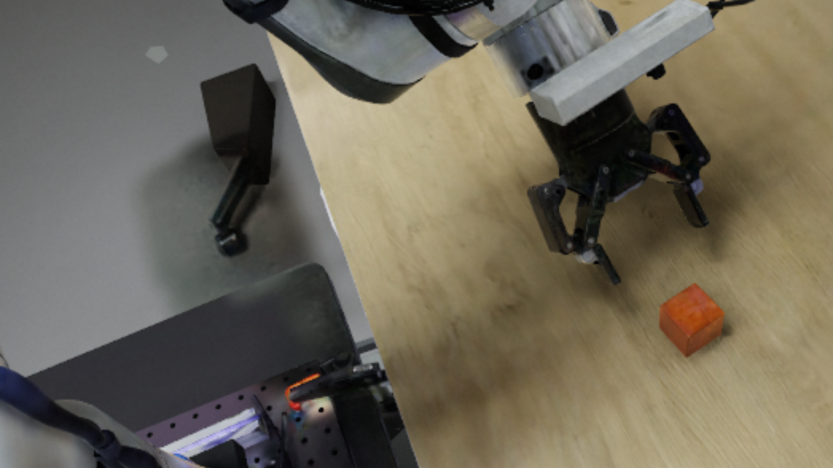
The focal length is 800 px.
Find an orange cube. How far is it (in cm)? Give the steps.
Location: (682, 327)
Edges: (672, 297), (710, 341)
Size in pixels = √((710 − 672)² + (341 − 297)²) = 58 px
Real size ≈ 5.3 cm
Distance from the camera = focal length × real size / size in pixels = 800 × 5.3 / 58 = 73.1 cm
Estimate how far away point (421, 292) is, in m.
0.78
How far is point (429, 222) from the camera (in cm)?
82.2
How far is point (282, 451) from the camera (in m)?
0.79
